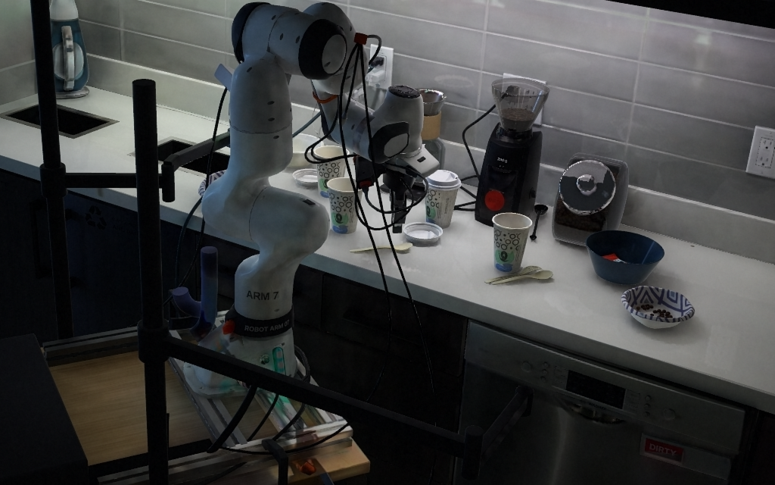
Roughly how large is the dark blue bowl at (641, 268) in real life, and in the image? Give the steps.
Real size: about 15.8 cm
Edge pixels: (590, 257), (662, 257)
Apparent size = 662 - 590 = 72 px
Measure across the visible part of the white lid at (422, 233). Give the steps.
Real size: about 9.2 cm
Edge pixels: (404, 233), (442, 233)
Apparent size = 442 - 404 = 38 px
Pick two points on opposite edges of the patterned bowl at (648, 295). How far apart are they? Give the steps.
Real size: about 14.4 cm
Edge pixels: (623, 302), (693, 314)
Apparent size = sqrt((693 - 623)^2 + (314 - 302)^2) = 71 px
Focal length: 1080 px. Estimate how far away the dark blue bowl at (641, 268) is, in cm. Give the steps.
Depth = focal length * real size / apparent size = 1080 * 15.8 / 72 = 237.0 cm
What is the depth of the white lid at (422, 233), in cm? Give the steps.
Depth = focal length * real size / apparent size = 1080 * 9.2 / 38 = 261.5 cm
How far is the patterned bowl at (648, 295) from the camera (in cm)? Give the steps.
Depth = focal length * real size / apparent size = 1080 * 14.4 / 71 = 219.0 cm
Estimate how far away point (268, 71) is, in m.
1.837
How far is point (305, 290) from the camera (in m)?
2.501
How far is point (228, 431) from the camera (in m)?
1.911
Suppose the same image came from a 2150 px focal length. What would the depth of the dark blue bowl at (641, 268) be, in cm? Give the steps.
Depth = focal length * real size / apparent size = 2150 * 15.8 / 72 = 471.8 cm
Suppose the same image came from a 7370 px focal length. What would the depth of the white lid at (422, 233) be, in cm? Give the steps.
Depth = focal length * real size / apparent size = 7370 * 9.2 / 38 = 1784.3 cm
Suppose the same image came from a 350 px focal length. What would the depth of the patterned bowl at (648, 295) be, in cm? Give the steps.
Depth = focal length * real size / apparent size = 350 * 14.4 / 71 = 71.0 cm
